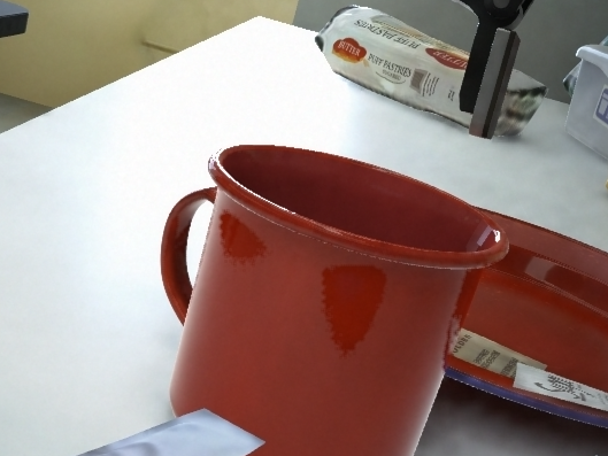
I'm trying to figure out how much farther back the point at [68, 331] is than the red cup at [286, 346]. Any idea?
Answer:
2.9 in.
I'm trying to figure out how much farther back the point at [446, 5] is than the white packet at [558, 385]. Any idea?
Answer:
46.0 in.
I'm trying to figure out how much farther back the point at [362, 33] is than the point at [552, 370]. Any idea?
Answer:
26.1 in.
I'm trying to figure out how much farther back the point at [406, 2] is than the point at [523, 253]. Any idea?
Answer:
39.0 in.
